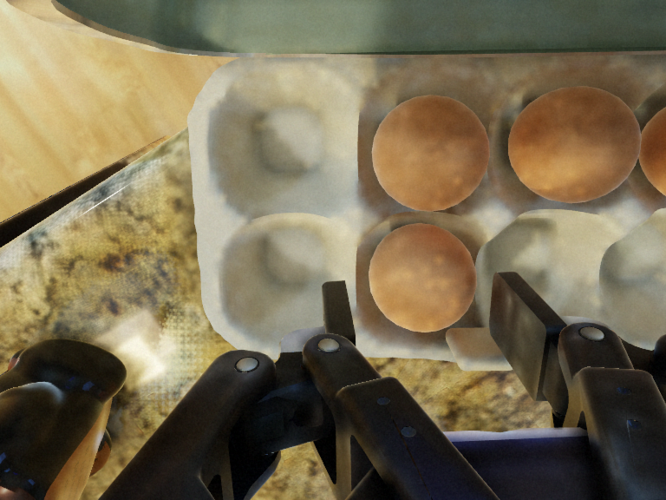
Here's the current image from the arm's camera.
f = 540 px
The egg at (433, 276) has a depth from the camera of seventeen centimetres.
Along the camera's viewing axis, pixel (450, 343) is nineteen centimetres out.
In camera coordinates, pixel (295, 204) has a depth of nineteen centimetres.
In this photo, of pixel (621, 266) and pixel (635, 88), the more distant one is pixel (621, 266).
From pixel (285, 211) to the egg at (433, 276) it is six centimetres.
